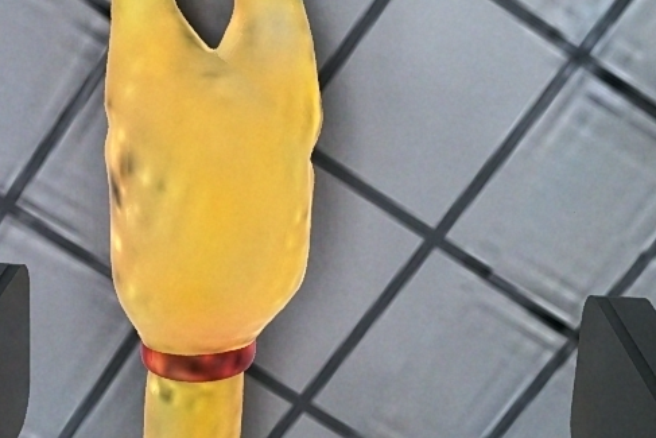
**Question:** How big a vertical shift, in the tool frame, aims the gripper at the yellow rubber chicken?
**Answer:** up by 1.0 cm

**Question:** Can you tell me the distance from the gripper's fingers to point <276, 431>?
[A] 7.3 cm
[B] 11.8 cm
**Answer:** B

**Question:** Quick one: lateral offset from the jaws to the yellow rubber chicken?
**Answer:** left by 1.4 cm

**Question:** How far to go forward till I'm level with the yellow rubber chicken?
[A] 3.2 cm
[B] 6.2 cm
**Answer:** B

